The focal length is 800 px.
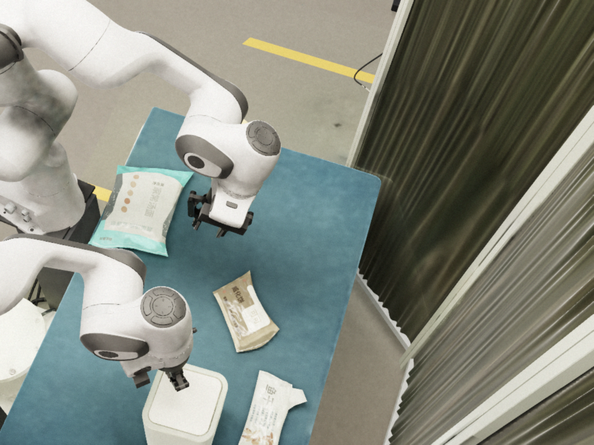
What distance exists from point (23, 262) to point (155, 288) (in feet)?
0.685

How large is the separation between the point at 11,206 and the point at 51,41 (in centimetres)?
66.6

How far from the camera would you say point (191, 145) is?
1.384 metres

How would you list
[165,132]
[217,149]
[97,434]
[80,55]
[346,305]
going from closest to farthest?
1. [80,55]
2. [217,149]
3. [97,434]
4. [346,305]
5. [165,132]

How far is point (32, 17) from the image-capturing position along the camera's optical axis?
1237mm

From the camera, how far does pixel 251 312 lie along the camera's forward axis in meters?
1.801

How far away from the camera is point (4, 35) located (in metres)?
1.244

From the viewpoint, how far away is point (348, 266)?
1.907m

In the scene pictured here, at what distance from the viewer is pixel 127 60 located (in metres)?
1.298

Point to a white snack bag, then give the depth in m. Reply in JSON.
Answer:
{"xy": [279, 399], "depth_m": 1.720}

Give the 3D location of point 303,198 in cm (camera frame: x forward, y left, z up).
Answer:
(198.0, -1.6, 5.9)

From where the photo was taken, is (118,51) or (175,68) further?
(175,68)

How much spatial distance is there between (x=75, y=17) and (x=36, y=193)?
591mm

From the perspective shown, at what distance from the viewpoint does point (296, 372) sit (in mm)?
1772

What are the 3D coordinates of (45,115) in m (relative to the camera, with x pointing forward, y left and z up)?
(1.563, 0.489, 0.208)

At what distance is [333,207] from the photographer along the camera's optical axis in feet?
6.487

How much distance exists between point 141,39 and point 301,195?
736 millimetres

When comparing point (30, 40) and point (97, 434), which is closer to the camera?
point (30, 40)
